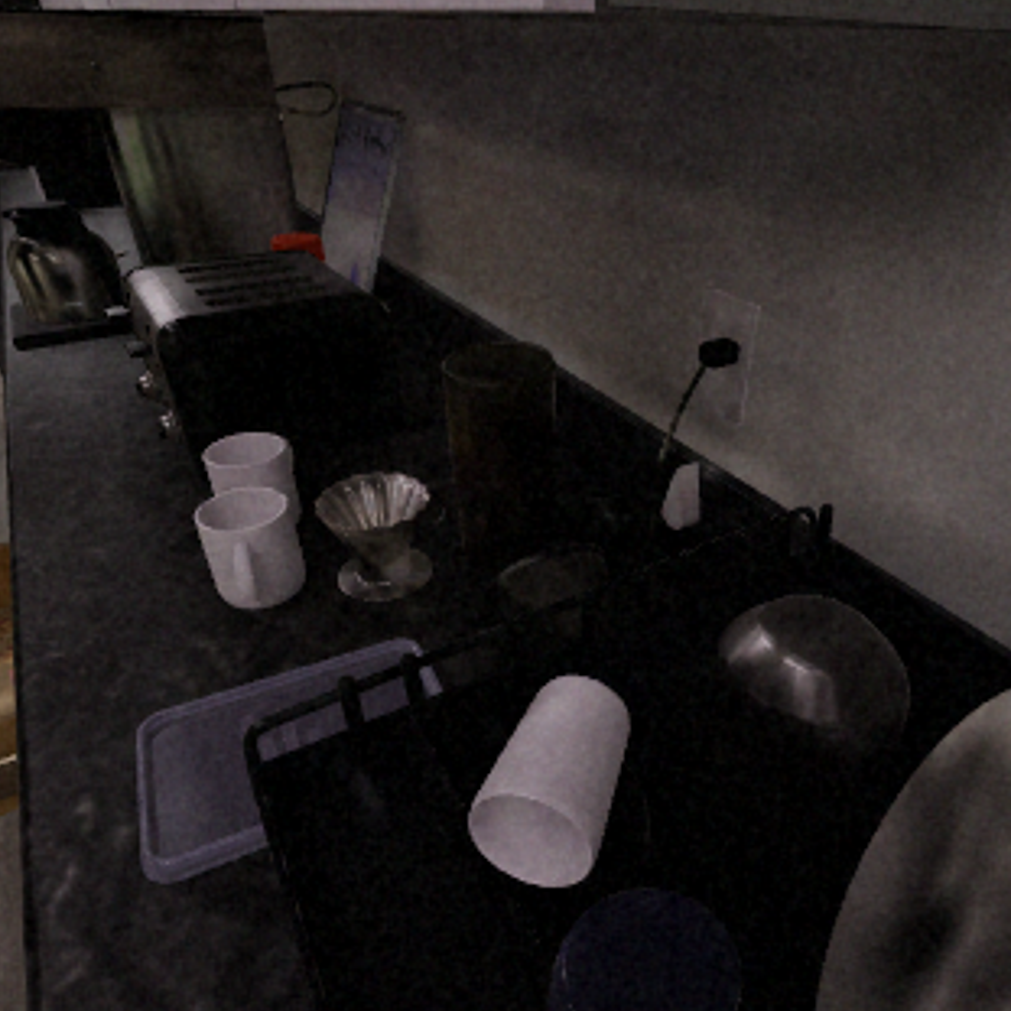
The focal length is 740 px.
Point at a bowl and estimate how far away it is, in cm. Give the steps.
Pixel: (817, 765)
Edges: (765, 860), (827, 598)
Apparent size = √((827 − 765)² + (860 − 598)²) = 269 px
Actual size ≈ 16.8 cm
Distance = focal length × actual size ÷ apparent size = 740 × 16.8 ÷ 269 = 46.2 cm
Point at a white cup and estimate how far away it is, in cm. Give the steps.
Pixel: (534, 824)
Edges: (519, 877), (586, 676)
Apparent size = √((586 − 519)² + (877 − 676)²) = 212 px
Actual size ≈ 9.1 cm
Distance = focal length × actual size ÷ apparent size = 740 × 9.1 ÷ 212 = 31.8 cm
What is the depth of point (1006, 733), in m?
0.252
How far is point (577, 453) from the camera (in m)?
0.933
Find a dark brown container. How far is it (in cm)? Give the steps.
Pixel: (515, 512)
Edges: (452, 459), (555, 459)
Apparent size = 555 − 452 = 103 px
Actual size ≈ 9.4 cm
Distance = focal length × actual size ÷ apparent size = 740 × 9.4 ÷ 103 = 67.5 cm
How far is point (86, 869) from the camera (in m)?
0.473
